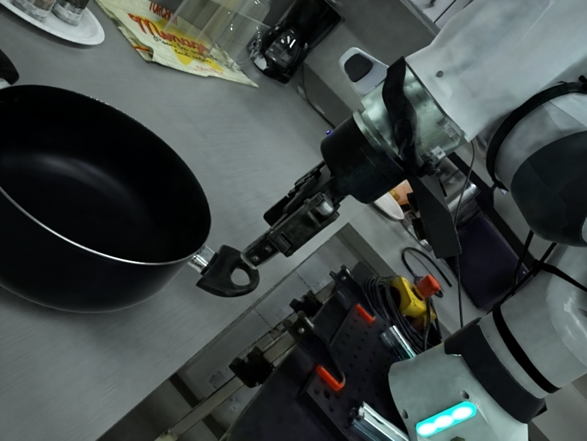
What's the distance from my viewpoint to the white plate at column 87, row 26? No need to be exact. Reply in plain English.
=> It's roughly 85cm from the lens.
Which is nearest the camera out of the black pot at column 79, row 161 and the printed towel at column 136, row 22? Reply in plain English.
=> The black pot is nearer.
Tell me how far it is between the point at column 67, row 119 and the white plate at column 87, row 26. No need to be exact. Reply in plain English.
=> Around 45cm.
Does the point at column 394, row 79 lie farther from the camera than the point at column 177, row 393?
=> no
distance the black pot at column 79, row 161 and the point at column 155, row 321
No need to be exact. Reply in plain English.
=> roughly 23cm
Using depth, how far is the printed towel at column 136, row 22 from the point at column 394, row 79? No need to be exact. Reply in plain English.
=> Just about 93cm.
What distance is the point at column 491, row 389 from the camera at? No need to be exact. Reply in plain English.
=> About 51cm from the camera.
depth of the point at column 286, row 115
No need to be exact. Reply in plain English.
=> The depth is 144cm.
